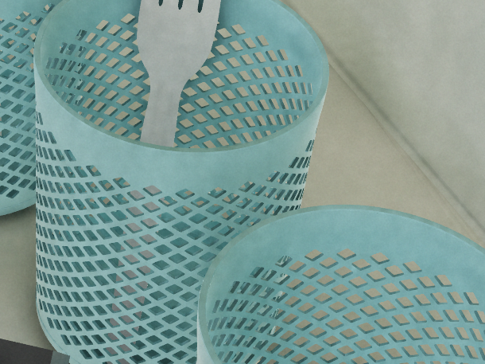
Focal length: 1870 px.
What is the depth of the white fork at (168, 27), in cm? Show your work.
Actual size ~ 2.5 cm
Edges: (138, 22), (214, 35)
Apparent size = sqrt((214 - 138)**2 + (35 - 22)**2) = 77 px
Distance from the camera = focal length * actual size / apparent size = 1870 * 2.5 / 77 = 60.7 cm
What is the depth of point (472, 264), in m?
0.516
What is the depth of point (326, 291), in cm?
54.3
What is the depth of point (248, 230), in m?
0.517
